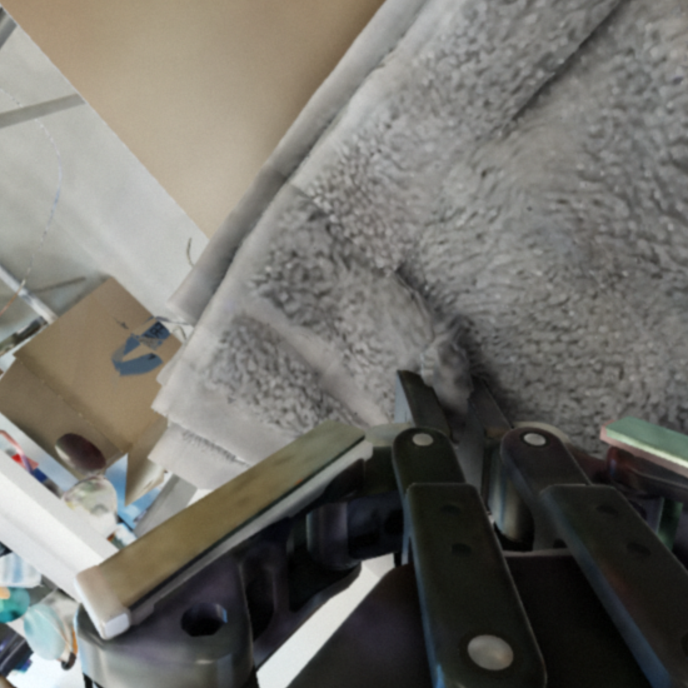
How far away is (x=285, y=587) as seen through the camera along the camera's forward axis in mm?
106

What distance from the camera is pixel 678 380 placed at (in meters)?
0.133

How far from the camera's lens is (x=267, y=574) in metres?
0.102

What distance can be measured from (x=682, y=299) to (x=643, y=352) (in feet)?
0.053

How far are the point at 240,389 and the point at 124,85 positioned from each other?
0.112m

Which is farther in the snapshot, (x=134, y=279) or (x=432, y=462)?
(x=134, y=279)

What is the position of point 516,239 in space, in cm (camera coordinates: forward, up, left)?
(14.8, 2.4, -4.0)

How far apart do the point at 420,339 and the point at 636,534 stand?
0.074 m

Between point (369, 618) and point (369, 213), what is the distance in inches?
4.04

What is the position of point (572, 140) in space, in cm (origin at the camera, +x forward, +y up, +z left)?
(13.6, 4.4, -4.9)

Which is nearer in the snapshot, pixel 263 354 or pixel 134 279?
pixel 263 354

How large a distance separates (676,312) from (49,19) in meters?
0.200

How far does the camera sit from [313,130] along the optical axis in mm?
170

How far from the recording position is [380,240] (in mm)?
161

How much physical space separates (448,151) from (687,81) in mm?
49

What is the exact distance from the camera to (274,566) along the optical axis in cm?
10.1

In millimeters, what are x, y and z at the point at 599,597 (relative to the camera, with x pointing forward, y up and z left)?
(86, -34, -35)

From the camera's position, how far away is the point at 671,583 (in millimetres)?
82

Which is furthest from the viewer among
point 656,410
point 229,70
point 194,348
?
point 229,70

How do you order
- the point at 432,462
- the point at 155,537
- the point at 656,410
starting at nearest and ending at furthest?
the point at 155,537 < the point at 432,462 < the point at 656,410

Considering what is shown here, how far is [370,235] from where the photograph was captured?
161 millimetres

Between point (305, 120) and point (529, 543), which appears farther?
point (305, 120)

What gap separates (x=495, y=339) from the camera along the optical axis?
0.510 ft
